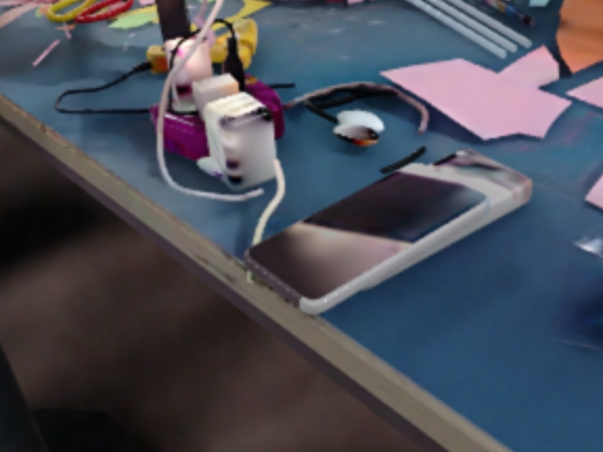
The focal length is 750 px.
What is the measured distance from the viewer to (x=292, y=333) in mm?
495

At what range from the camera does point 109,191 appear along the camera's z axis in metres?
0.635

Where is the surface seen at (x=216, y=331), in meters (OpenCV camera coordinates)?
(-0.178, 0.223, 1.535)

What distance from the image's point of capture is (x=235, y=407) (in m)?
1.361

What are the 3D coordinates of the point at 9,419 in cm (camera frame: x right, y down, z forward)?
(-38.0, 25.3, 94.1)

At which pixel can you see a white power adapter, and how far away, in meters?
[243,168], 0.570 meters

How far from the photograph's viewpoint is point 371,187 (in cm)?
52.2

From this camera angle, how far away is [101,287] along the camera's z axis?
66.17 inches

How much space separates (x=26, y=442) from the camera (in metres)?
0.981

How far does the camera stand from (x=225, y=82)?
0.604 metres

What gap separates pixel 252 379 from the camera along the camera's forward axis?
1416 mm

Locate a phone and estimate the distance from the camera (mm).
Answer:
(298, 262), 457 mm
